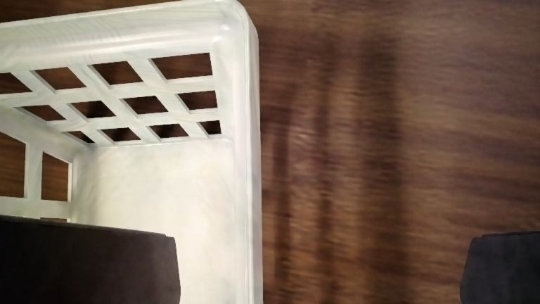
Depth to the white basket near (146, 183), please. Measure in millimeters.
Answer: 200 mm
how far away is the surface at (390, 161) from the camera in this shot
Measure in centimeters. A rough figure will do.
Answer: 19 cm
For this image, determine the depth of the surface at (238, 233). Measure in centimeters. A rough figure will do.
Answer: 14 cm
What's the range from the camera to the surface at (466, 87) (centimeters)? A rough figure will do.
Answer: 18 cm
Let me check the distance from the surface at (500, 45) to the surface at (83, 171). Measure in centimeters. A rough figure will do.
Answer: 14 cm
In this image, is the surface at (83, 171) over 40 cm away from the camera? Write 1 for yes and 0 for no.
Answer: 0
